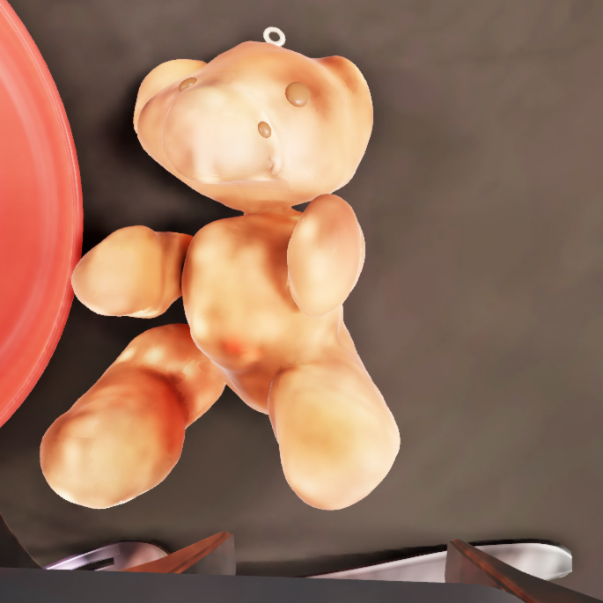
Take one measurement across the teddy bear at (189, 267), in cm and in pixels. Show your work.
Physical span ≈ 6.9 cm
Endpoints: (74, 267), (361, 268)
Span in the image = √((361 − 74)² + (268 − 267)²) = 287 px
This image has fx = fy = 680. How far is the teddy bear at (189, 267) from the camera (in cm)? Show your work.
Depth = focal length × physical span / span in the image = 680 × 6.9 / 287 = 16.3 cm
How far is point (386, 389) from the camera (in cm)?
21.5
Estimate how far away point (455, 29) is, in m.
0.199
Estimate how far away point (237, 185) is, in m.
0.167
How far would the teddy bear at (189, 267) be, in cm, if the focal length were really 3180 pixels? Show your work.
Depth = focal length × physical span / span in the image = 3180 × 6.9 / 287 = 76.5 cm
